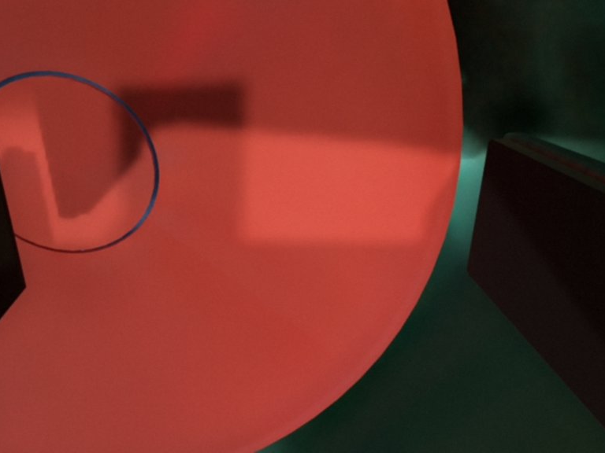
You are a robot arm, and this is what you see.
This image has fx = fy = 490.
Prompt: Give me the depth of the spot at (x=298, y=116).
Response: 103 mm

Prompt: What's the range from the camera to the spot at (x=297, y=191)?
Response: 110 mm

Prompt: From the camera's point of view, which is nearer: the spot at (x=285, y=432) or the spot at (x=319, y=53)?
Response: The spot at (x=319, y=53)

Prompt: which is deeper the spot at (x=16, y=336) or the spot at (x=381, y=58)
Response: The spot at (x=16, y=336)

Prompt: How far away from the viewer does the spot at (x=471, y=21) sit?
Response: 124 mm

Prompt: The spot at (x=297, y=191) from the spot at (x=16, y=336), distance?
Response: 80 mm

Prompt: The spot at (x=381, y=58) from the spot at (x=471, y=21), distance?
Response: 43 mm

